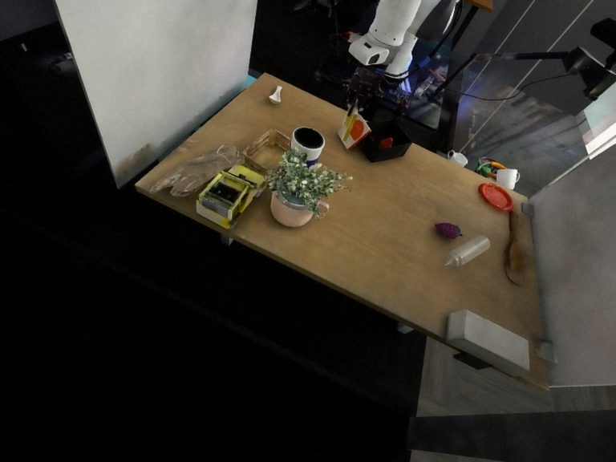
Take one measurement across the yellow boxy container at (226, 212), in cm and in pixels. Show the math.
Real size ≈ 11.4 cm
Opposite edges: (212, 180), (246, 207)
Apparent size = √((246 - 212)² + (207 - 180)²) = 43 px
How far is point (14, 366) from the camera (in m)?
1.062
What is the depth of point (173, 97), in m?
0.879
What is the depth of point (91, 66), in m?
0.597
